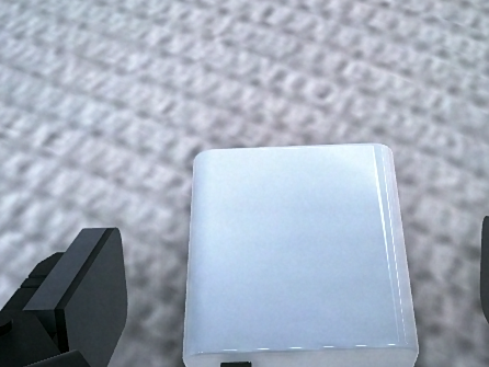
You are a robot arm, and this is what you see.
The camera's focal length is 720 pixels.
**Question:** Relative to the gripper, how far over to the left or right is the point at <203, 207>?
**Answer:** 0.022 metres left.

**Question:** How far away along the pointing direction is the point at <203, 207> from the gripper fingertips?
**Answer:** 0.012 metres.

